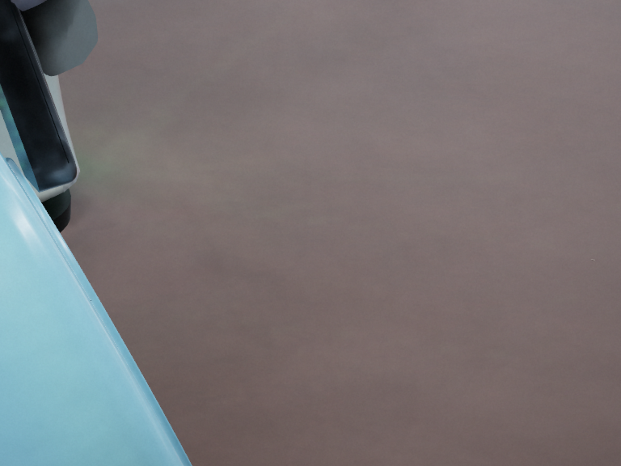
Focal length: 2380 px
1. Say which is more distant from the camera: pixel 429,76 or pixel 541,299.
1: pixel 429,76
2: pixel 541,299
1: pixel 429,76
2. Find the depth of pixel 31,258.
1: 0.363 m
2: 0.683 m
1: 0.363 m
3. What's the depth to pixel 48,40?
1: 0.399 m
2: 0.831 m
1: 0.399 m
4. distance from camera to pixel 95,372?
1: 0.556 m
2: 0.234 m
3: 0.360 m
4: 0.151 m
3: 0.360 m
